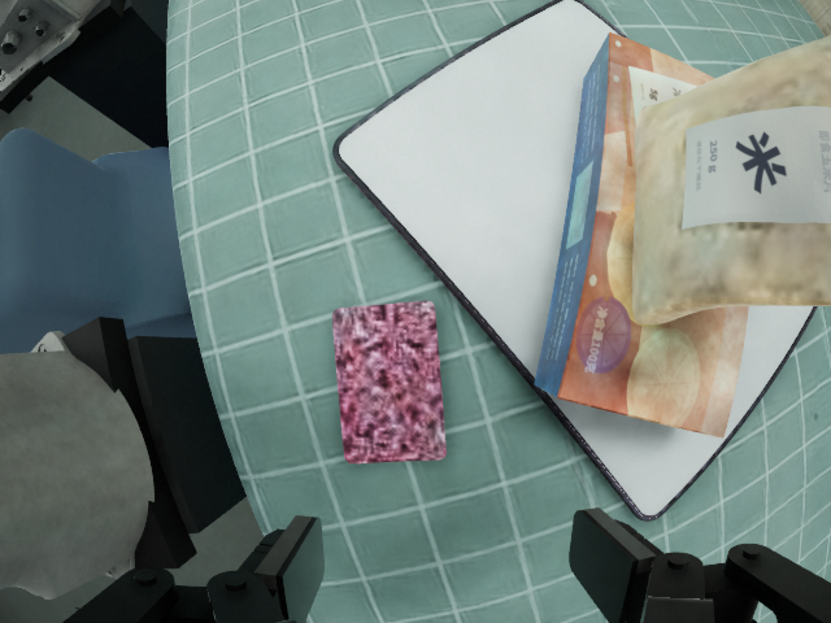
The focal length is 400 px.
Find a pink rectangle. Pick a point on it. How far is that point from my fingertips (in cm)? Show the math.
Where the fingertips would meet: at (449, 543), depth: about 10.7 cm
Pink rectangle: at (395, 410), depth: about 20.9 cm
Ahead = object depth - fingertip depth = 20.9 - 10.7 = 10.2 cm
Right of the fingertips: about -2.1 cm
Down from the fingertips: about -1.7 cm
Total distance = sqrt(ahead^2 + right^2 + down^2) = sqrt(10.2^2 + (-2.1)^2 + (-1.7)^2) = 10.6 cm
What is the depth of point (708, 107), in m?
0.117
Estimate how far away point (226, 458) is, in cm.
28.5
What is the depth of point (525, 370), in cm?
20.0
